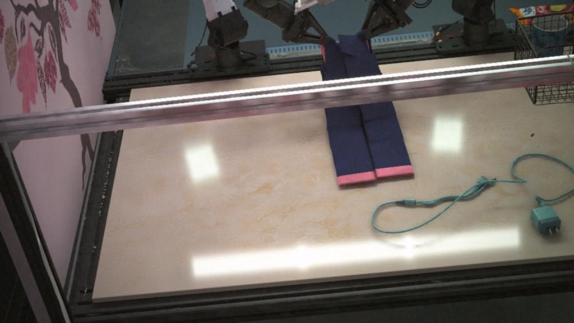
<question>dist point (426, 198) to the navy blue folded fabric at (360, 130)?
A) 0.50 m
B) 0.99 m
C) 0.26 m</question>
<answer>C) 0.26 m</answer>
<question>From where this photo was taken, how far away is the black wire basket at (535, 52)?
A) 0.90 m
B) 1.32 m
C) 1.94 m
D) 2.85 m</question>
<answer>B) 1.32 m</answer>
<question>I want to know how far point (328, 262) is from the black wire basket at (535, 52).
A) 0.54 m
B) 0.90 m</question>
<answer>A) 0.54 m</answer>
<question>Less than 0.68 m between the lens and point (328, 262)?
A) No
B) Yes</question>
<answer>A) No</answer>
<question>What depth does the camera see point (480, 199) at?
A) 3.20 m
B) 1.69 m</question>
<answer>B) 1.69 m</answer>
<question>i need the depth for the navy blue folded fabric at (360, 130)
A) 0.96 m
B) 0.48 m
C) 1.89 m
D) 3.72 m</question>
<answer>C) 1.89 m</answer>
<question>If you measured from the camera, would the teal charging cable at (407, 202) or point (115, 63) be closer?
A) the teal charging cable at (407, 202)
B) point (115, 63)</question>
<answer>A) the teal charging cable at (407, 202)</answer>
